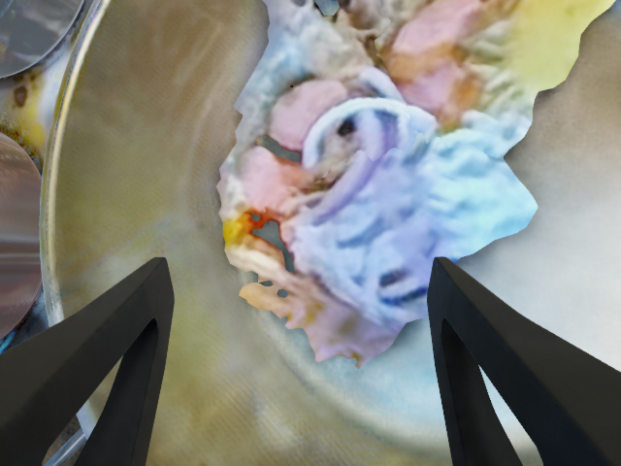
Can you tell me the distance from the gripper's fingers to pixel x=26, y=91?
0.308 m

What lateral offset separates pixel x=88, y=423 from the gripper's fingertips?
0.088 m left

What forward distance along the gripper's axis separates the fingertips from pixel x=433, y=16?
0.163 m

Which way is pixel x=433, y=16 from the fingertips, left or right, and how far?
0.060 m right

